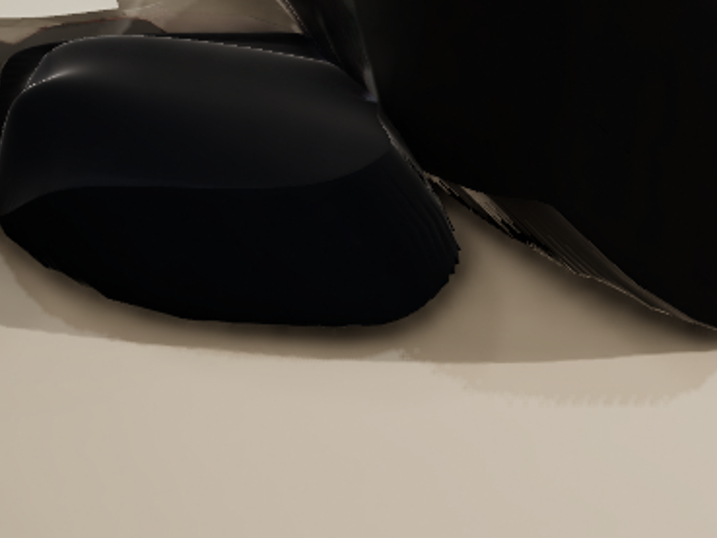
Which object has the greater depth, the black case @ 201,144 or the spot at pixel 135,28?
the spot at pixel 135,28
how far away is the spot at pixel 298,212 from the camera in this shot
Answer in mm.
approximately 758 mm
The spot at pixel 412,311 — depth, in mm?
approximately 759 mm
